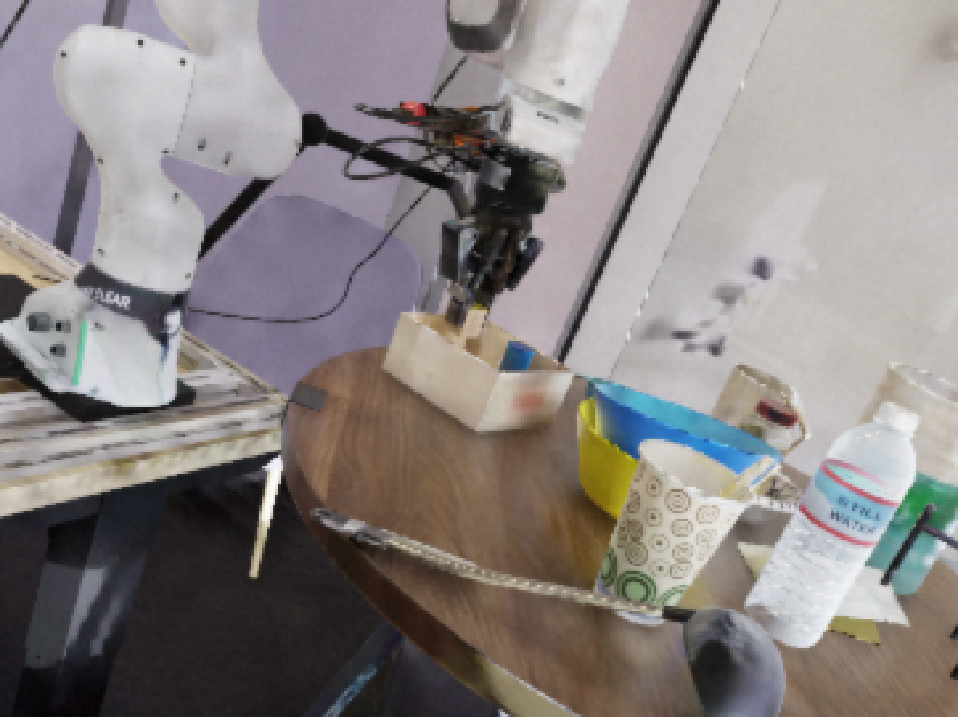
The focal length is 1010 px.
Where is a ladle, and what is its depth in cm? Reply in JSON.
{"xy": [734, 673], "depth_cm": 58.1}
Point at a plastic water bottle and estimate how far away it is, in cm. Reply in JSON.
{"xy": [821, 522], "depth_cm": 74.6}
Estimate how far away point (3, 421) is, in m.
1.100
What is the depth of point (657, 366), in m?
2.683
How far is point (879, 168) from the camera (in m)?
2.323
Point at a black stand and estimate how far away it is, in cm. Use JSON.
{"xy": [948, 541], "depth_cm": 87.5}
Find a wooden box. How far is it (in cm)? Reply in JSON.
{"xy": [422, 339], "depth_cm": 96.5}
